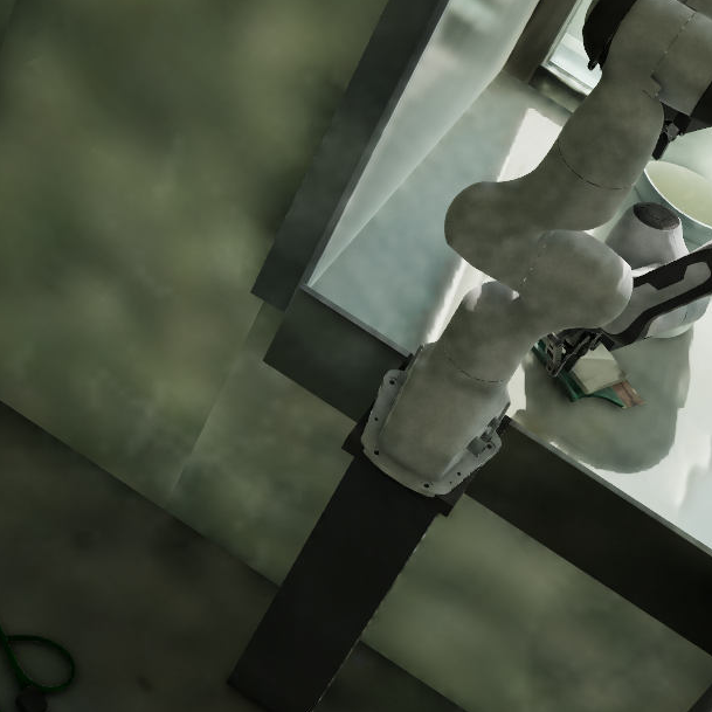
Operator: Camera-to-point (82, 178) range? Reply in plain English.
Robot: I'd say 322cm.
Operator: is the green wide scraper at (624, 391) closer than 180cm to the camera
Return a boolean.
Robot: false
Operator: Is the camera more than 800cm away from the power cord at (26, 699)? Return a boolean.
Robot: false
Operator: Say the depth of point (631, 658). Reply in plain English.
Robot: 328cm.
Operator: What is the depth value of point (359, 423)? Reply in plain English.
Robot: Point (359, 423) sits about 287cm away.
Operator: I want to know how far point (448, 384) is from the camera. Reply in plain English.
Robot: Approximately 282cm.
